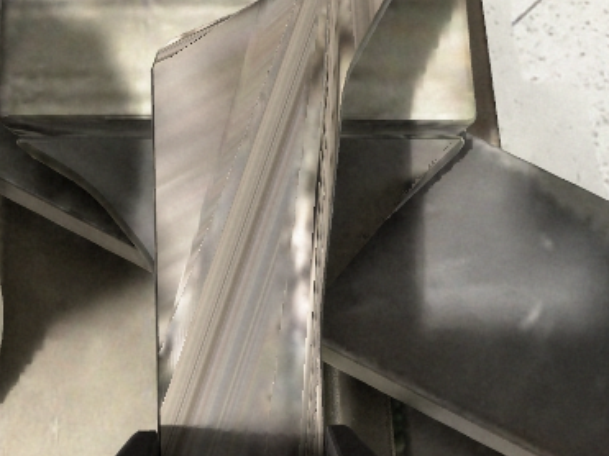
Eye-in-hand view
I need to know: is pixel (160, 264) over 50mm from the camera?
(A) Yes
(B) No
-> A
How far from the camera would you say pixel (97, 343) is?
(A) 96mm
(B) 210mm
-> B
what is distance of pixel (261, 177) to the camera
(A) 71mm
(B) 121mm
-> B
